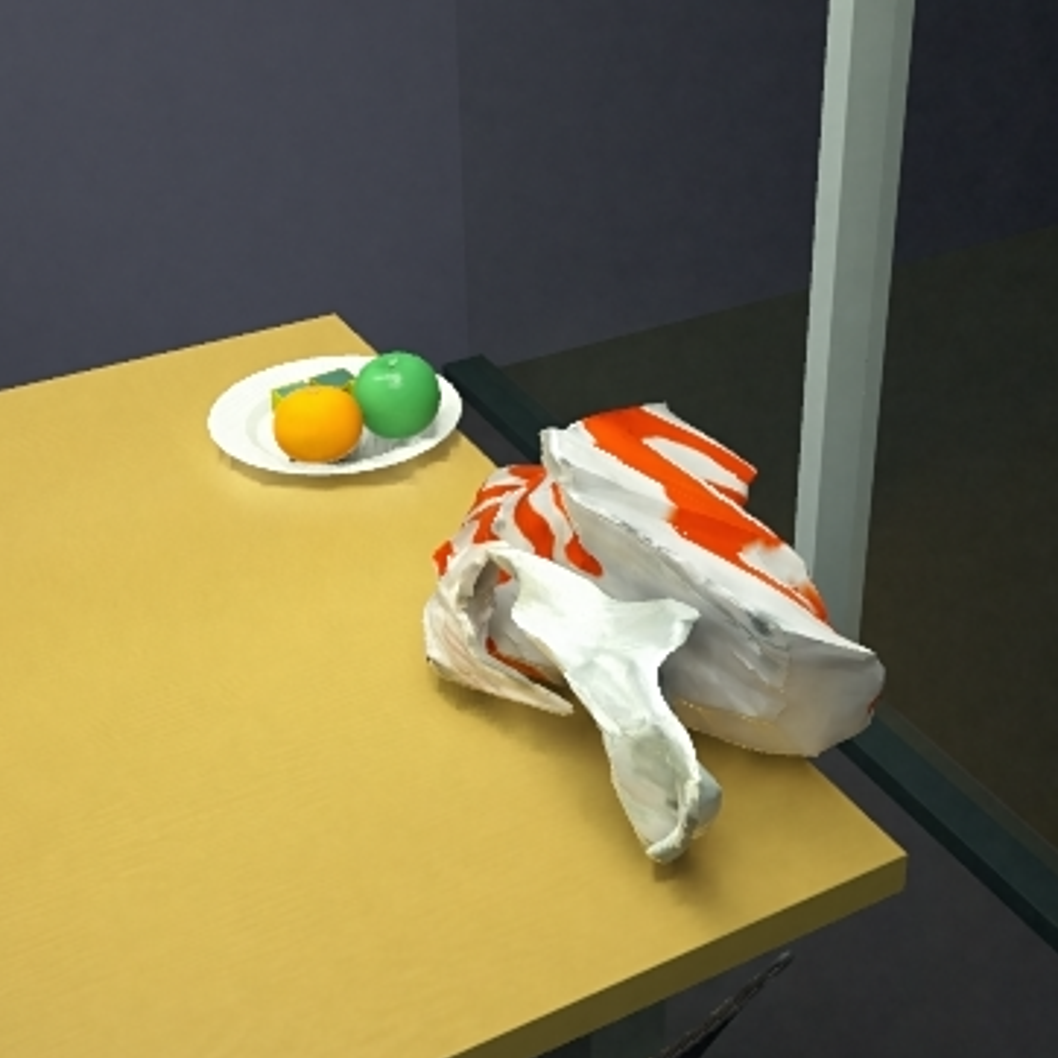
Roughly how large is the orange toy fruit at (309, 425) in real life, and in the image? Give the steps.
Actual size ≈ 7.5 cm
Endpoints: (272, 425), (361, 425)
Size in pixels = 361 − 272 = 89 px
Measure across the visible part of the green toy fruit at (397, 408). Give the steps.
Actual size ≈ 7.7 cm
Endpoints: (397, 354), (397, 441)
Size in pixels = 441 − 354 = 87 px
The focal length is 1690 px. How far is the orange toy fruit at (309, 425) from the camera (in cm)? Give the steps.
Distance = focal length × actual size ÷ size in pixels = 1690 × 7.5 ÷ 89 = 142.4 cm
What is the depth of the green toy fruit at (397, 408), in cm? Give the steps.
Distance = focal length × actual size ÷ size in pixels = 1690 × 7.7 ÷ 87 = 149.6 cm
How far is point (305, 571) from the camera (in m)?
1.322
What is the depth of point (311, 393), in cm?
145.1
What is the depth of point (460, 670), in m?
1.145
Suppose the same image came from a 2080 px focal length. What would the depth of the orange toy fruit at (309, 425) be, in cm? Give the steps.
Distance = focal length × actual size ÷ size in pixels = 2080 × 7.5 ÷ 89 = 175.3 cm
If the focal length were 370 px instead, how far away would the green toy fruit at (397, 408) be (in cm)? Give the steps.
Distance = focal length × actual size ÷ size in pixels = 370 × 7.7 ÷ 87 = 32.7 cm
